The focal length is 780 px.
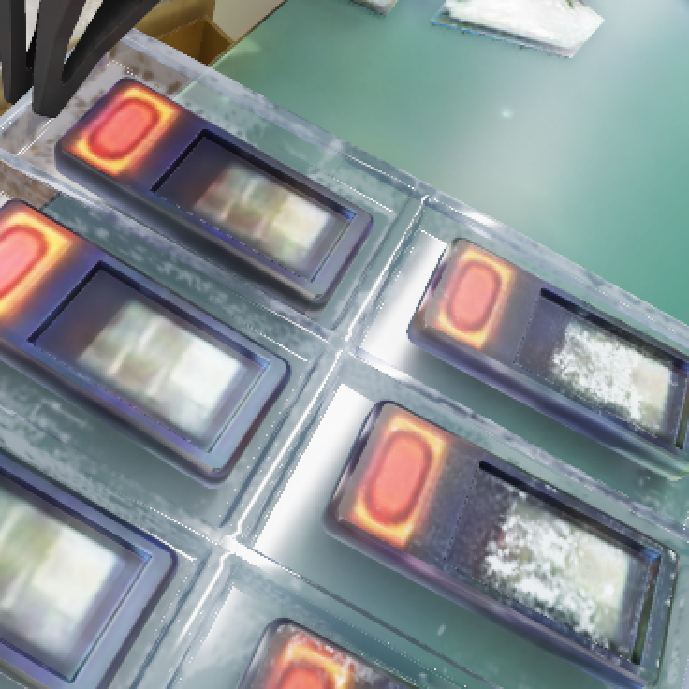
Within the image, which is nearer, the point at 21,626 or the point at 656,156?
the point at 21,626

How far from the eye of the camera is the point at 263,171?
1.085 ft

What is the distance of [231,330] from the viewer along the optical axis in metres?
0.28

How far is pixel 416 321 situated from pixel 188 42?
1.616 feet

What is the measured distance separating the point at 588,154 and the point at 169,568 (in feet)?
1.04

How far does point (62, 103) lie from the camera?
32.3 centimetres

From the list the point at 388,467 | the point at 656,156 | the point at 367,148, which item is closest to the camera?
the point at 388,467

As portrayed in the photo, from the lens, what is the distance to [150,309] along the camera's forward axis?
11.21 inches

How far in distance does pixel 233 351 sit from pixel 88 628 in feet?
0.35

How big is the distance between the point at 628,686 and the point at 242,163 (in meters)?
0.24

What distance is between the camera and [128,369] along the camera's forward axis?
27.1 centimetres

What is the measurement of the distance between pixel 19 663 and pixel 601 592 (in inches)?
7.66

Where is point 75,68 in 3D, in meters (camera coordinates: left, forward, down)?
(0.112, 0.319, -0.114)

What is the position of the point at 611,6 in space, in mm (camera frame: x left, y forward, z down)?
(-166, 506, -212)

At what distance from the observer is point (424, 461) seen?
0.28m

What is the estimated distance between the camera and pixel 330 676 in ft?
0.78

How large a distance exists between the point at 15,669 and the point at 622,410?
9.46 inches

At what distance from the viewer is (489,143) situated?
0.41m

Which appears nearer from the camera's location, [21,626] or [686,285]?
[21,626]

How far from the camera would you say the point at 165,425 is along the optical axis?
265 mm

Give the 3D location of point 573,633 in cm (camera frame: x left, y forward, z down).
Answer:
(-7.6, 26.7, 9.7)

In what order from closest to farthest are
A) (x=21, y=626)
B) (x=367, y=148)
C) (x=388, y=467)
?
(x=21, y=626)
(x=388, y=467)
(x=367, y=148)
